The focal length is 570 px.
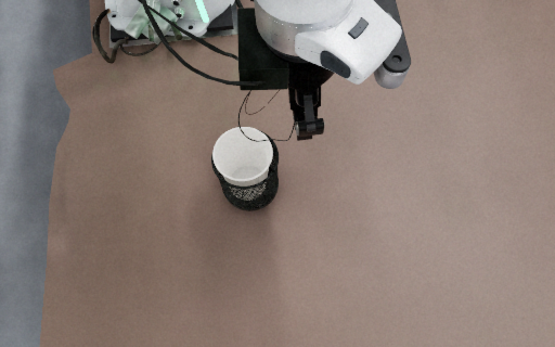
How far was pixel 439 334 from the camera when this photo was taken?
0.749 metres

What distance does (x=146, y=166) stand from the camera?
0.863 m

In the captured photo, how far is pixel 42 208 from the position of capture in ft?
5.409

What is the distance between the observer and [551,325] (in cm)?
74.8

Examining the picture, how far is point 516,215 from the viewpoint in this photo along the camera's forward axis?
0.811m

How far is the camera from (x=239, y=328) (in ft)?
2.499

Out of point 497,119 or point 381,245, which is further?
point 497,119

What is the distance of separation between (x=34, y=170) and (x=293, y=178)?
1135mm

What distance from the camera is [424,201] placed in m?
0.825

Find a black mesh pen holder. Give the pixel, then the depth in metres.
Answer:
(231, 198), 0.834 metres

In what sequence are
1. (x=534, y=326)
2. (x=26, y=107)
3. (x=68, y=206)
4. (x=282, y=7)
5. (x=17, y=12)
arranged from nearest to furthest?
(x=282, y=7), (x=534, y=326), (x=68, y=206), (x=26, y=107), (x=17, y=12)

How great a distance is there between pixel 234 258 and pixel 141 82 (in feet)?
1.098

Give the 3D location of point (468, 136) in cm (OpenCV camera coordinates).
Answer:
(29.0, -5.7, 86.4)

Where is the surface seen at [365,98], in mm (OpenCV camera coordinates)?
(139, -119, 897)

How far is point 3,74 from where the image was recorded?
6.046 feet

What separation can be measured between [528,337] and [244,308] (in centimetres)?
37.5

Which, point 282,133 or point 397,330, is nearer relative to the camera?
point 397,330

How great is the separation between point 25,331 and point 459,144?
1.234 m
